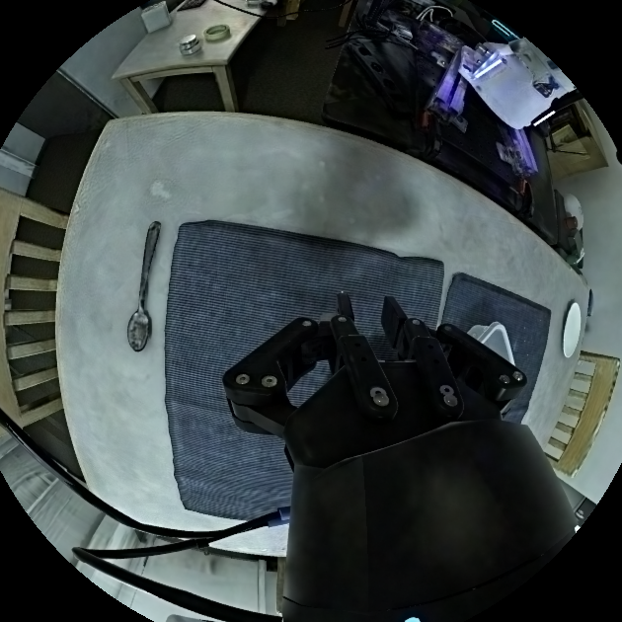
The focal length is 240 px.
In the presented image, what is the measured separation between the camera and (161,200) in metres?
0.23

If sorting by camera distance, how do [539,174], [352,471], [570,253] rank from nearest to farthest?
[352,471]
[539,174]
[570,253]

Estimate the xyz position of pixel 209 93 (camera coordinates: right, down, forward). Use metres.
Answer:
(-0.547, -1.182, 0.835)

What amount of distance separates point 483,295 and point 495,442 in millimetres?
344

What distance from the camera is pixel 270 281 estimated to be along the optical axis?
0.829 feet

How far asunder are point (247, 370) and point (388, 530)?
7.1 cm

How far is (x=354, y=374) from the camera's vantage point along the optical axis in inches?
3.15

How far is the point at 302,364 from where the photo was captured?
12.5cm

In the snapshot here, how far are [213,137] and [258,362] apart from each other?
291 mm

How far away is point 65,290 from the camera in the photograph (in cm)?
21.6

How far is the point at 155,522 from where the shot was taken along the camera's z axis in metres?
0.27

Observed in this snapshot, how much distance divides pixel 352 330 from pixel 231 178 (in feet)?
0.76

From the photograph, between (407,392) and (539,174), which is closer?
(407,392)

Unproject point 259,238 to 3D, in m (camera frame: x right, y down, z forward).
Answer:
(-0.056, -0.078, 0.246)

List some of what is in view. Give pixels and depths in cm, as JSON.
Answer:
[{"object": "white plate", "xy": [571, 322], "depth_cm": 34.4}, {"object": "silver spoon", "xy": [141, 325], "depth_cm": 23.8}]

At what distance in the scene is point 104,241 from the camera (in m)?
0.22

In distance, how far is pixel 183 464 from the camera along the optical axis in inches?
10.27

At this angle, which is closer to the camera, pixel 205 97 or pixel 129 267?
pixel 129 267
